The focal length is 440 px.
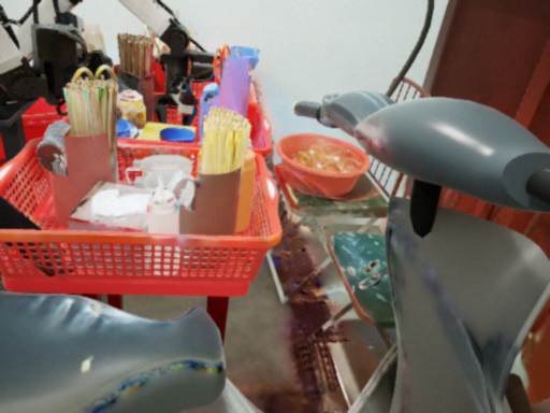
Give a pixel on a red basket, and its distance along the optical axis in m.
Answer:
(31, 236), 0.631 m

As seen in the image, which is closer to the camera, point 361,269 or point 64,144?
point 64,144

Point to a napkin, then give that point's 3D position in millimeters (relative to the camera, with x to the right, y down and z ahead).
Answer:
(105, 208), at (-276, 3, 717)

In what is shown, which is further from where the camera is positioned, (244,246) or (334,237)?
(334,237)

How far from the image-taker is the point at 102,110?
2.452 feet

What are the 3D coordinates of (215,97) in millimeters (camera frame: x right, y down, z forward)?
(-142, -261, 1048)

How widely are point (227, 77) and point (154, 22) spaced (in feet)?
0.770

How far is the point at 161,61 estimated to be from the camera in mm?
1148

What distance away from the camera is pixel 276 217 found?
2.473ft

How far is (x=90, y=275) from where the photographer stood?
0.718 metres

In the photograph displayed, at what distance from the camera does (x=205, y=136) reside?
654 millimetres

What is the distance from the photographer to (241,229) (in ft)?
2.910

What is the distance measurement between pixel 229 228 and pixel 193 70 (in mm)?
556

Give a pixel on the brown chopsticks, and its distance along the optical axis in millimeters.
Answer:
(140, 47), 1048 millimeters

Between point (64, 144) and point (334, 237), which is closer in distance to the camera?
point (64, 144)

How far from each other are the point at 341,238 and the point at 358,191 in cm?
34.7

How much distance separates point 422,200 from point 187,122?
2.417 ft

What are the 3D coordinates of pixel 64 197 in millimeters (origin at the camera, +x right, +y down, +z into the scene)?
(-381, -17, 796)

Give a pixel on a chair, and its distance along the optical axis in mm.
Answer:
[360,196], 1600 mm

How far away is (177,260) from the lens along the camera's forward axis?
0.745 meters

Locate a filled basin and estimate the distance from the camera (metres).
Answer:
(344, 164), 1.648 metres

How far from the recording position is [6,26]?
73.7cm
